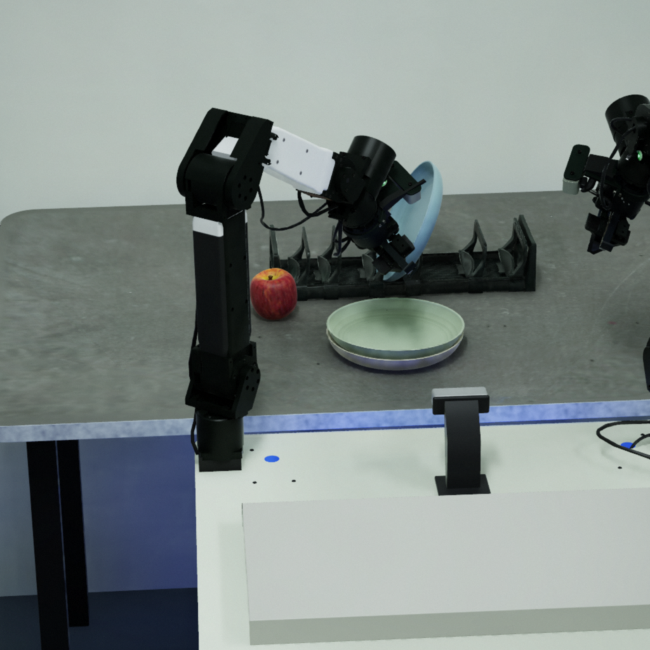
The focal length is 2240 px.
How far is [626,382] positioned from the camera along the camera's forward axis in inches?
122.41

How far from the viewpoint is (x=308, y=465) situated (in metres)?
2.889

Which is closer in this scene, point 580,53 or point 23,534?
point 580,53

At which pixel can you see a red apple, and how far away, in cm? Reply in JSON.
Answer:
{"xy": [268, 292], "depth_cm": 326.5}

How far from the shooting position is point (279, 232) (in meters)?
3.601

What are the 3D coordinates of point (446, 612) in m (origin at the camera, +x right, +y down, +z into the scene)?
(0.136, 0.320, 2.494)

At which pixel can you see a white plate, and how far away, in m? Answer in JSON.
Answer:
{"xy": [426, 360], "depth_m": 3.122}

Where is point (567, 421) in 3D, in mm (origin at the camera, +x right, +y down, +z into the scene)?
(428, 171, 3950)

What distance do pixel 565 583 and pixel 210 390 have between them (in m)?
0.562

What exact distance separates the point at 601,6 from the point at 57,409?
118.0cm

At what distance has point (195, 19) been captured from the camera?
3584 mm

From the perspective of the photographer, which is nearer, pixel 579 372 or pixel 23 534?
pixel 579 372

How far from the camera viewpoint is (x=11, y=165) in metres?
3.666

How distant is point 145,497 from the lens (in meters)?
3.951

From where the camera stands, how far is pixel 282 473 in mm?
2871

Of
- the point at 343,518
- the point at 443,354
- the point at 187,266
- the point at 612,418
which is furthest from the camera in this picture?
the point at 612,418

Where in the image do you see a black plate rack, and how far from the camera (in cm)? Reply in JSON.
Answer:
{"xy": [435, 271], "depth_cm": 342.9}

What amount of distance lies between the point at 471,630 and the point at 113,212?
1387mm

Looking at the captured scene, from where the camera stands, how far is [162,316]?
3.315 m

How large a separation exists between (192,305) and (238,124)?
0.627 m
